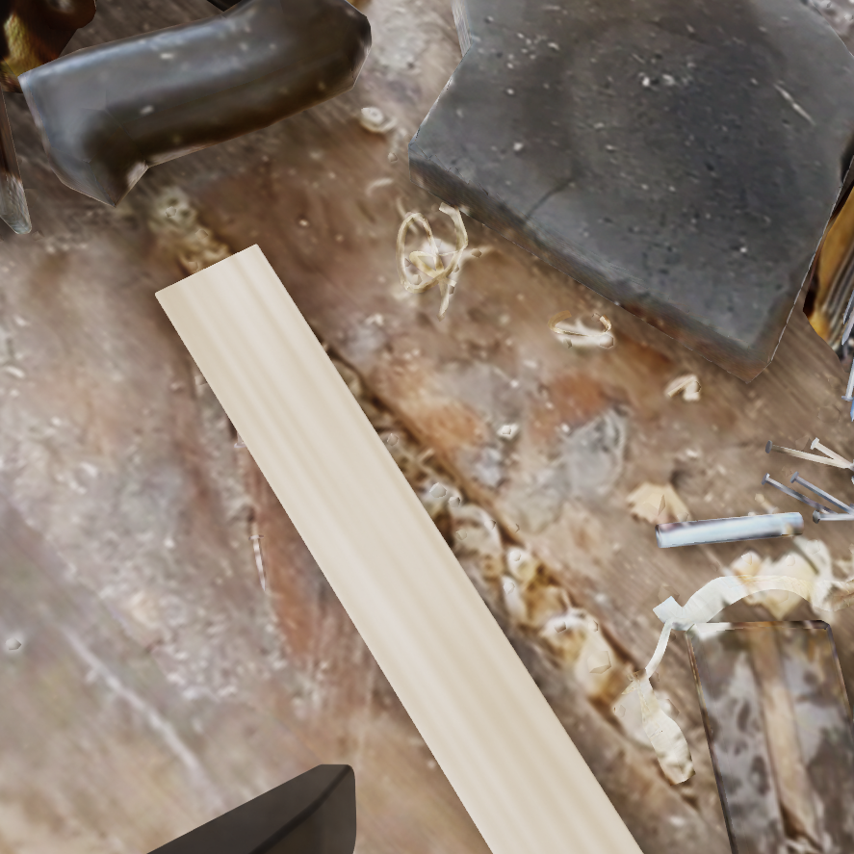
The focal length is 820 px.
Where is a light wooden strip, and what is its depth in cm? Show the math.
Position in the image: (489, 691)
Edges: (365, 643), (468, 578)
Span in the image = √((468 − 365)² + (643 − 578)²) = 122 px
Real span ≈ 3.4 cm
Depth = focal length × real span / span in the image = 820 × 3.4 / 122 = 22.9 cm
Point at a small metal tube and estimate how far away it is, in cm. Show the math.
Position in the image: (734, 527)
Edges: (655, 536), (803, 523)
Span in the image = √((803 − 655)² + (536 − 523)²) = 149 px
Real span ≈ 4.9 cm
Depth = focal length × real span / span in the image = 820 × 4.9 / 149 = 27.0 cm
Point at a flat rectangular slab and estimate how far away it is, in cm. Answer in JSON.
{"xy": [789, 691], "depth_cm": 25.3}
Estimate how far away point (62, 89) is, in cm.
23.7
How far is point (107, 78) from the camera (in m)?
0.239
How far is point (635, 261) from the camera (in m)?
0.263
